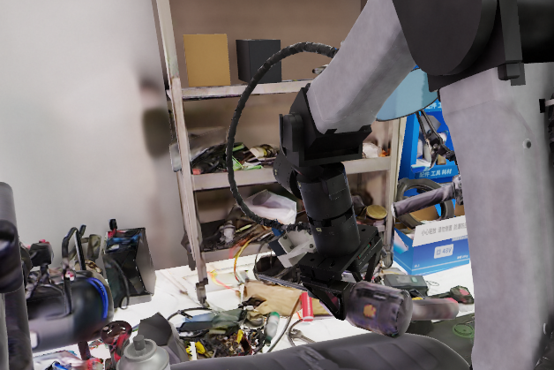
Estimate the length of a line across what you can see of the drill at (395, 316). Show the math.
Actual size ≈ 6.2 cm
Endpoints: (391, 338), (401, 289)
Size in the image = sqrt((401 - 391)^2 + (338 - 289)^2) = 50 px
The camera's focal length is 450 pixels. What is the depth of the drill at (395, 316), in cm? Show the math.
Distance = focal length * actual size / size in the image = 450 * 6.2 / 50 = 55.8 cm
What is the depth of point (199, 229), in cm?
219.8
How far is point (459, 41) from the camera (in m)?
0.243
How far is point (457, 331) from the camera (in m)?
2.102
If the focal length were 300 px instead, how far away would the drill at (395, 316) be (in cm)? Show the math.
Distance = focal length * actual size / size in the image = 300 * 6.2 / 50 = 37.2 cm
